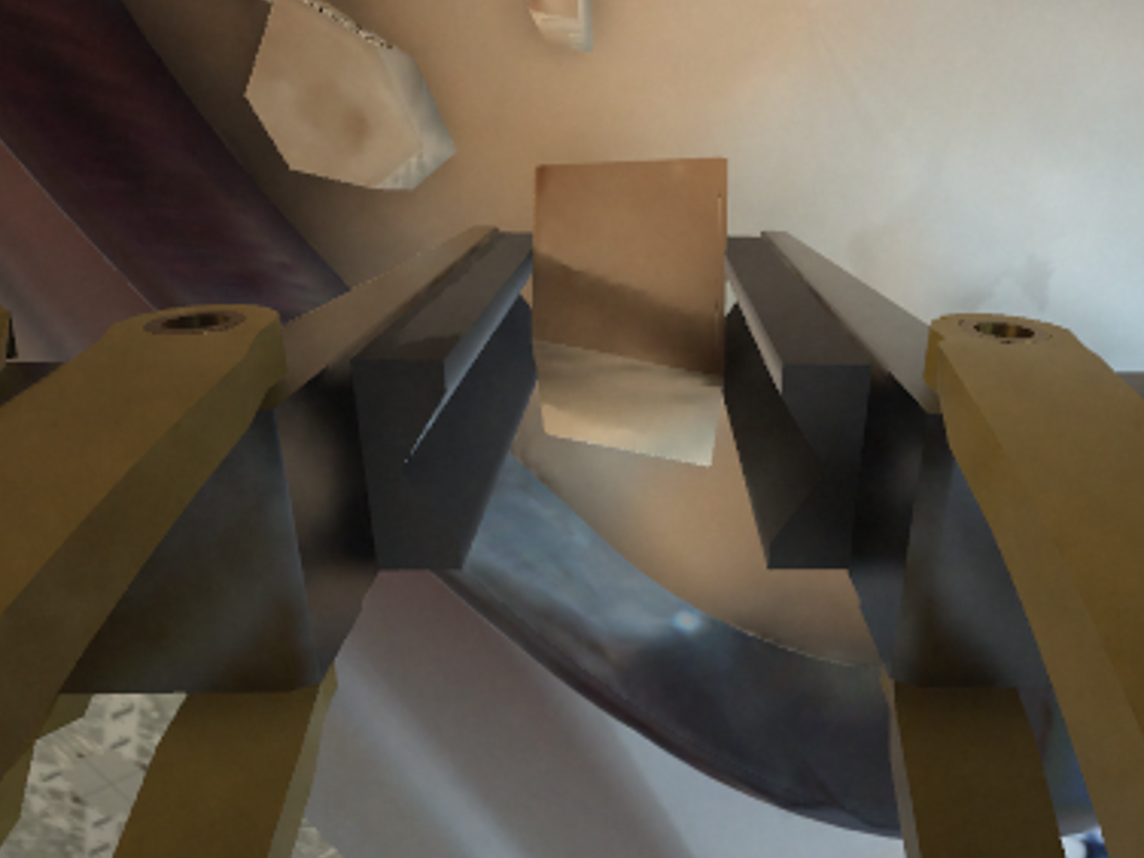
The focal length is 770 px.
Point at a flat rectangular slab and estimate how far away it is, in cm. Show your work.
Position in the image: (606, 387)
Opposite edges: (629, 162), (629, 450)
Span in pixels = 450 - 162 = 288 px
Physical span ≈ 4.6 cm
Depth = focal length · physical span / span in pixels = 770 · 4.6 / 288 = 12.3 cm
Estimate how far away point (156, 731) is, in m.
1.35
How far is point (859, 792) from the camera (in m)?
0.19
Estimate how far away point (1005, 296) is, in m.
0.18
